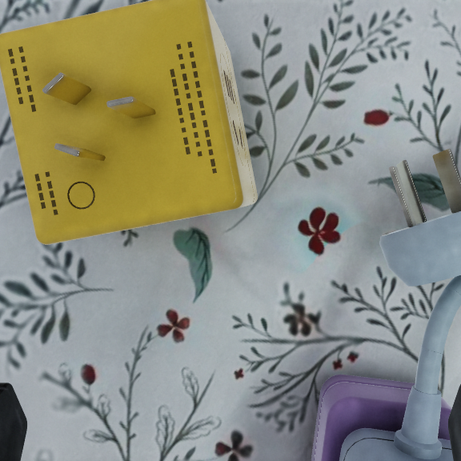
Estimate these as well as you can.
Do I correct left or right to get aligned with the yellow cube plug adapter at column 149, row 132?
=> Left.
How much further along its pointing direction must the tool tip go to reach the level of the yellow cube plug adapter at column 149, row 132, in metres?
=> Roughly 0.067 metres.
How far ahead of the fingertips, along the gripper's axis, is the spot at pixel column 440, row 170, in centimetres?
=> Roughly 7.9 centimetres.
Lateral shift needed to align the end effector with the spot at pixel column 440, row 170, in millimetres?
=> 59 millimetres right.
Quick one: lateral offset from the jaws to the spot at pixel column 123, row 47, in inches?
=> 1.3 inches left.
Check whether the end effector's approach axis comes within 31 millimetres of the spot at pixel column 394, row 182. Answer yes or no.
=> No.
